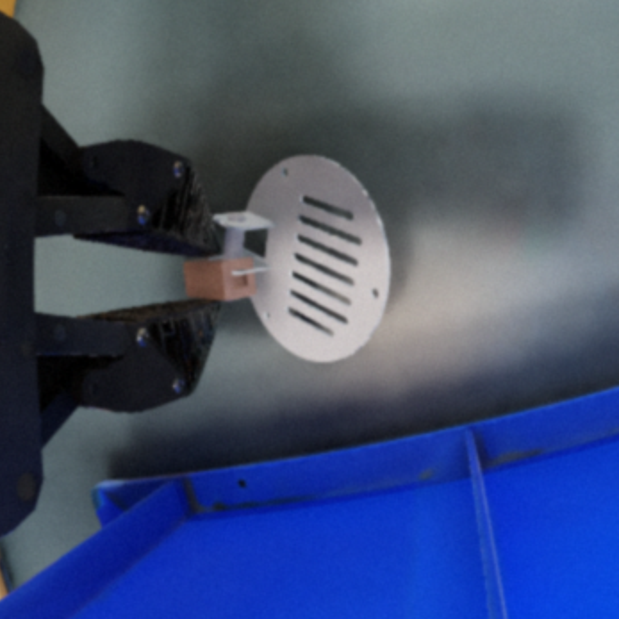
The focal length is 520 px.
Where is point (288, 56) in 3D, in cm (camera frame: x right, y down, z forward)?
(-1.4, -12.1, 23.1)

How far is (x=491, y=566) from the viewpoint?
9.7 centimetres

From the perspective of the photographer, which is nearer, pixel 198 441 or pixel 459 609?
pixel 459 609

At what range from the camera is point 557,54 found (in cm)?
19.9

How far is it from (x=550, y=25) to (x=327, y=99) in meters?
0.111

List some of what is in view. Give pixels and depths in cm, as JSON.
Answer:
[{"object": "slotted disc bracket", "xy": [213, 279], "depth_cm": 18.8}]

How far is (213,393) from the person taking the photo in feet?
0.814

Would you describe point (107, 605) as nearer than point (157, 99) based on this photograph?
Yes

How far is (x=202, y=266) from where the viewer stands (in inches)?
7.55

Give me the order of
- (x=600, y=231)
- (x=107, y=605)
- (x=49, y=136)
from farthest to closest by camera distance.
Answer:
(x=600, y=231) → (x=107, y=605) → (x=49, y=136)

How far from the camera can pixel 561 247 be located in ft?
0.670

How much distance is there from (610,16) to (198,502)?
30.6 centimetres

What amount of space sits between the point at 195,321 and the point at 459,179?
0.127m

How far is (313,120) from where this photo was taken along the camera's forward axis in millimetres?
229

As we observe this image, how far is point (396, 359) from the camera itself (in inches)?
8.86

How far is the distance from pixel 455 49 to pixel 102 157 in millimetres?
171

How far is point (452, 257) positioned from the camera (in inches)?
8.53

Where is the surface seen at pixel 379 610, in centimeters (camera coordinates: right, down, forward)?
(1.6, 8.1, 12.3)
